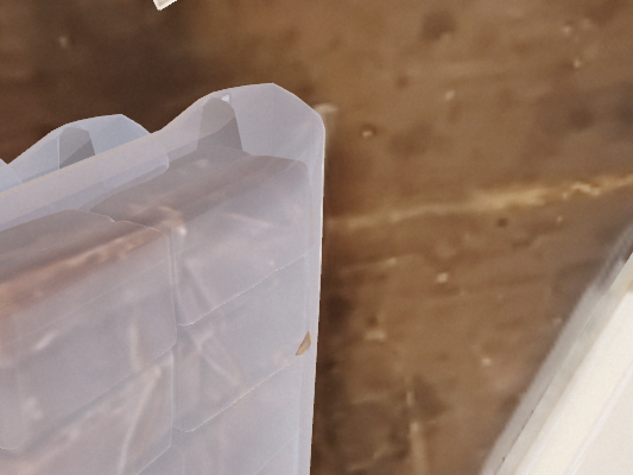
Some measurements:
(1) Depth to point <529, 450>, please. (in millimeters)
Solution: around 272 mm
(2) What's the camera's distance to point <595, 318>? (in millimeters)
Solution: around 260 mm
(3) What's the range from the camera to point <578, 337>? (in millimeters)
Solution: around 266 mm
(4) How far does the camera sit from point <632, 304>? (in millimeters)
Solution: around 248 mm
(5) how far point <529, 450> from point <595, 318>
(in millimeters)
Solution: around 48 mm
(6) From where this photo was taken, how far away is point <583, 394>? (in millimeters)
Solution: around 261 mm
